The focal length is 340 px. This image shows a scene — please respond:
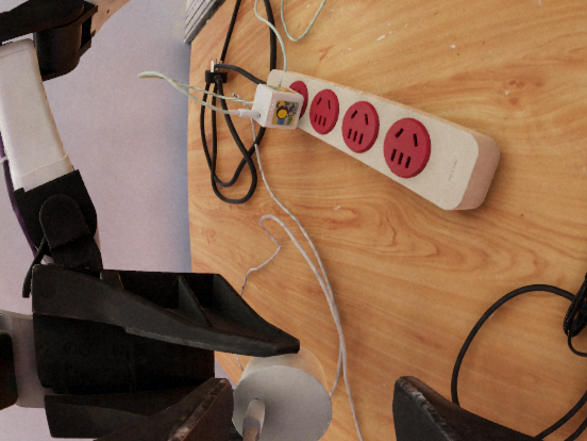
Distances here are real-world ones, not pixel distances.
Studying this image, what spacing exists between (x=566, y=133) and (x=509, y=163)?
3.9 cm

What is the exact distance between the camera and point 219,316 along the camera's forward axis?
0.163 m

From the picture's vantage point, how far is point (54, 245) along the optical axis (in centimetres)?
19.6

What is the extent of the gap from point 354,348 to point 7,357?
272mm

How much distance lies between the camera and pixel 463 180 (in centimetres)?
16.7

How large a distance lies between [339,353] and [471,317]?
15.0 centimetres

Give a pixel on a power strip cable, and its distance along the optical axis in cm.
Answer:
(241, 147), 42.7 cm

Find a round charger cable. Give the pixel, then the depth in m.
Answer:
(332, 306), 0.269 m

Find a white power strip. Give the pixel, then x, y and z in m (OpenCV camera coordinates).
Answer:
[431,145], at (0.079, -0.043, 0.183)

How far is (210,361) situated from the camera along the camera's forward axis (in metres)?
0.185

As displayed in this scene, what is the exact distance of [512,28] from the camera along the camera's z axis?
151mm

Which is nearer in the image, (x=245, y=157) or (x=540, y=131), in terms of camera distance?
(x=540, y=131)

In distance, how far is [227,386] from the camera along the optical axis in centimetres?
9.3

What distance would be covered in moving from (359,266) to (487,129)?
156 mm

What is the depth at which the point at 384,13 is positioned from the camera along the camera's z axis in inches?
9.20

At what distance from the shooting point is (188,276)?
6.93 inches

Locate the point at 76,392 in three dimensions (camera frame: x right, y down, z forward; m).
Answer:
(-0.123, 0.097, 0.150)

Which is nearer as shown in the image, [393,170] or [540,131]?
[540,131]

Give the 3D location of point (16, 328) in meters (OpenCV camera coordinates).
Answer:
(-0.143, 0.056, 0.131)
